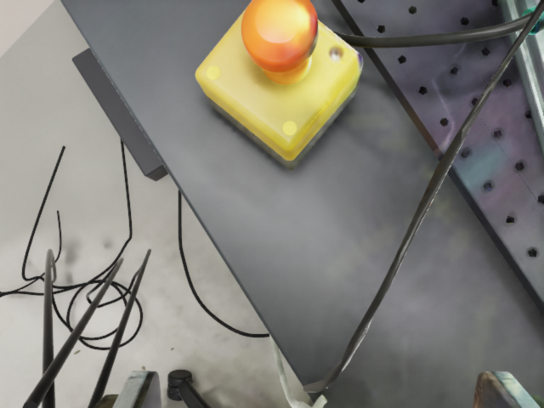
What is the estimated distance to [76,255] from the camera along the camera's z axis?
1072 mm

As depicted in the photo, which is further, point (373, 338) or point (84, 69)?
point (84, 69)

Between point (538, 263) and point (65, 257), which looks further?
point (65, 257)

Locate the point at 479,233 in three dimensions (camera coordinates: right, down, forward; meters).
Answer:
(0.140, 0.020, 0.274)

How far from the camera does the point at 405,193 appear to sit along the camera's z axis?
0.909ft

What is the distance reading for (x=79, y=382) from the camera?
1042 mm

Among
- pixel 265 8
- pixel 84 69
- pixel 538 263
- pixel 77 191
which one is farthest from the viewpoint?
pixel 77 191

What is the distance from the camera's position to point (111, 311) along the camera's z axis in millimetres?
1058

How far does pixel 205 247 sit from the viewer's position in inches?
42.17

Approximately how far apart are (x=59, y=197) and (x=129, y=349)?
44.1 centimetres

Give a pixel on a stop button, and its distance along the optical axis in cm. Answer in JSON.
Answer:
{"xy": [281, 70], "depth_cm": 20.5}

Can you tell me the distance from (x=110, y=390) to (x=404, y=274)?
1.01m

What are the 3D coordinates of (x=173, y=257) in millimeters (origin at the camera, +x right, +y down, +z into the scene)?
(-258, 139, 1069)

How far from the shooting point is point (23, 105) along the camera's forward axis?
111.0 cm

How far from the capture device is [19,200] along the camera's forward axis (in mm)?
1086

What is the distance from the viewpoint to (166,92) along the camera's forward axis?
285 millimetres

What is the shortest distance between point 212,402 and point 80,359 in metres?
0.36

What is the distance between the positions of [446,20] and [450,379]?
23.9cm
